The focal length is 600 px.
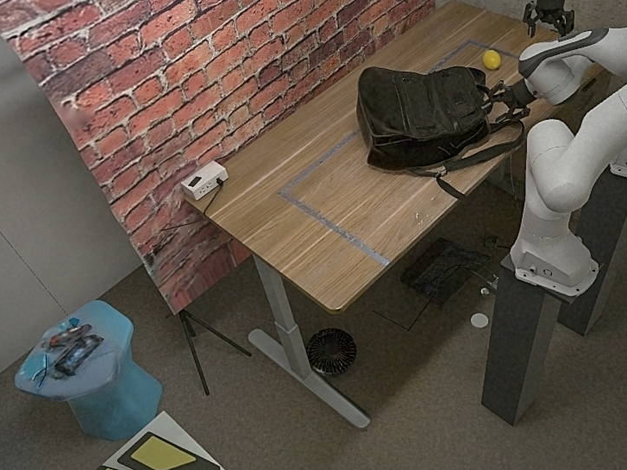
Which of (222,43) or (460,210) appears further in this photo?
(460,210)

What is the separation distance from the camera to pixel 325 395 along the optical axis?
93.28 inches

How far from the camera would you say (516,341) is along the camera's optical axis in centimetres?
183.1

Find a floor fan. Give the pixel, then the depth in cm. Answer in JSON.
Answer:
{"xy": [332, 362], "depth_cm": 243.6}

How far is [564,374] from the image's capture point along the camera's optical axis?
231.1cm

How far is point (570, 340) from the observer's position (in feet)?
7.89

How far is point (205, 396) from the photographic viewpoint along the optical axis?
2.48 metres

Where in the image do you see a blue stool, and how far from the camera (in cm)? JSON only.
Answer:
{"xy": [110, 389], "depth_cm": 214.6}

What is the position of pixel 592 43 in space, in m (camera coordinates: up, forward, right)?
(0.450, 1.422, 0.658)

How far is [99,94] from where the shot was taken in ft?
5.25

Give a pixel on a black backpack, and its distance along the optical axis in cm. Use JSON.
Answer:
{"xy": [415, 106], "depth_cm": 194.2}

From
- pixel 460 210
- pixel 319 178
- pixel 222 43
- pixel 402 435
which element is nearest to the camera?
pixel 222 43

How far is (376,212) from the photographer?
6.021ft

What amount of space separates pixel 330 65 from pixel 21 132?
3.903 feet

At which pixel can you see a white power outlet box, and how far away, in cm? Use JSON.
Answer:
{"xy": [216, 174], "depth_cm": 199.0}

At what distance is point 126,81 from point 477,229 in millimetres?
1812

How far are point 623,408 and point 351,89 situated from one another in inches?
61.05

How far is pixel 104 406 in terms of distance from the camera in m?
2.27

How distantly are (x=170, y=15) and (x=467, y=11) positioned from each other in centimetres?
137.9

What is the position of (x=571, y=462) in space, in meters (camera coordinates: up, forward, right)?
(-0.801, 2.092, 0.907)

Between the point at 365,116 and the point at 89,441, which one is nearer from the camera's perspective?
the point at 365,116
